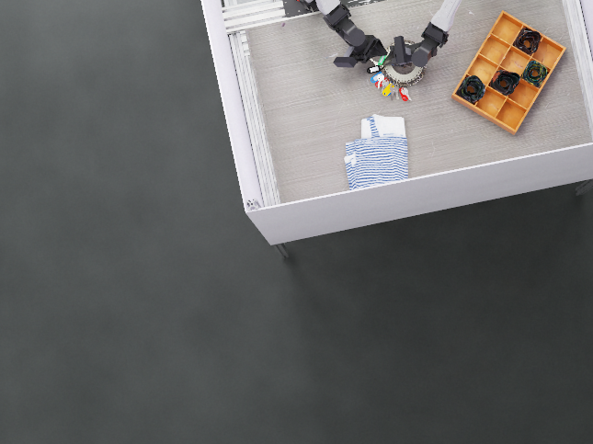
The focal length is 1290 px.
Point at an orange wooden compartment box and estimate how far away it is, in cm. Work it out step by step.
Pixel: (508, 114)
Edge pixels: (476, 53), (540, 91)
Size in pixels = √((540 − 476)² + (91 − 53)²) = 74 px
Real size ≈ 25.8 cm
Depth = focal length × real size / size in pixels = 1290 × 25.8 / 74 = 449.8 cm
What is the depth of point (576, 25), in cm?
452.8
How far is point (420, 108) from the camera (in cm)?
448.5
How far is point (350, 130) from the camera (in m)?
4.48
